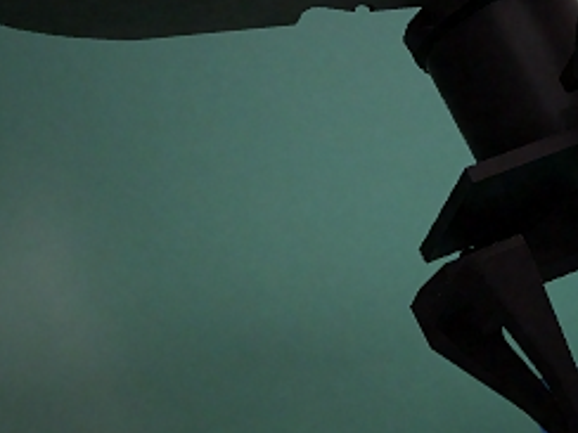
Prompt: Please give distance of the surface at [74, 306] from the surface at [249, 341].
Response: 0.09 m

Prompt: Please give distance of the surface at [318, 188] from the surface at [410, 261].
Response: 0.09 m

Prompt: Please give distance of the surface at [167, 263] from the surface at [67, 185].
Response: 0.10 m

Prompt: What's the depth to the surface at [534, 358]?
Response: 1.03 m

